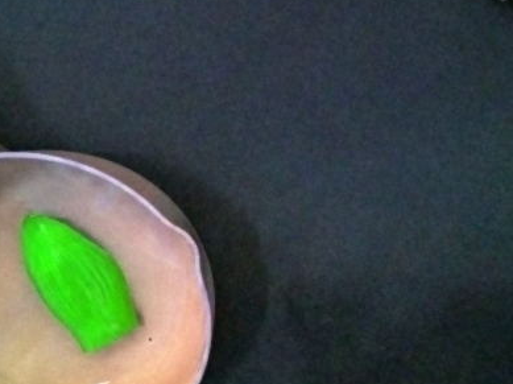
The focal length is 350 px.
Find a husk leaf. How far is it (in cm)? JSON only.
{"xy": [60, 269], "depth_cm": 13.4}
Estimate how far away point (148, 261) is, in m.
0.144
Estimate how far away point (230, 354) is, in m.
0.156
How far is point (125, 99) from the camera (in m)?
0.135
